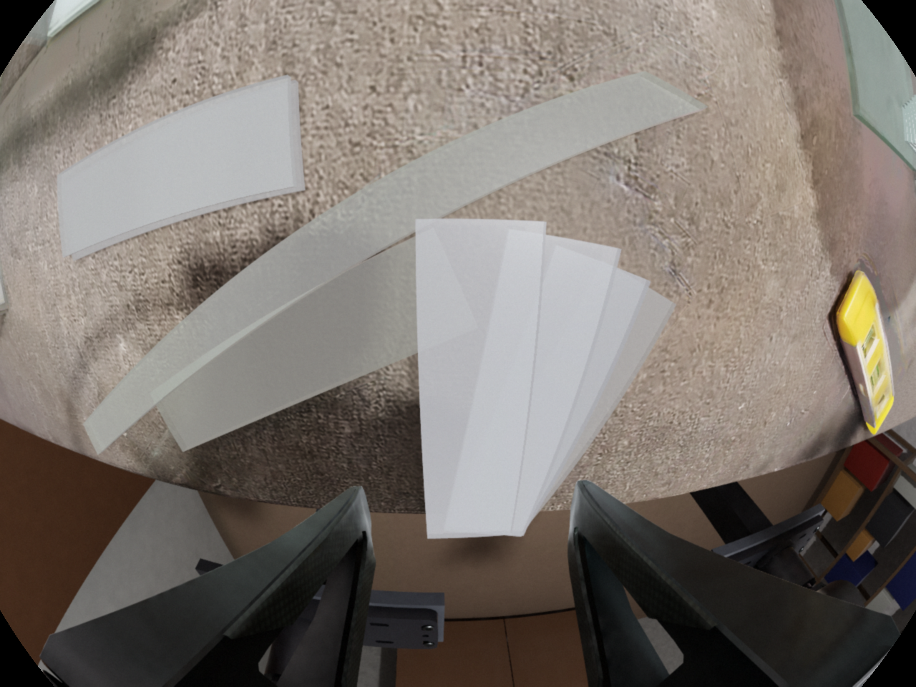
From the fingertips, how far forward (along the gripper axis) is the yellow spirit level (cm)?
about 6.4 cm
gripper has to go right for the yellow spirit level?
yes
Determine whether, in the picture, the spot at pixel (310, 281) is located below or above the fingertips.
above
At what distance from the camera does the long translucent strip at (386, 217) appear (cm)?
about 11.5 cm
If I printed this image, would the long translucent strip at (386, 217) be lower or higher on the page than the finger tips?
higher
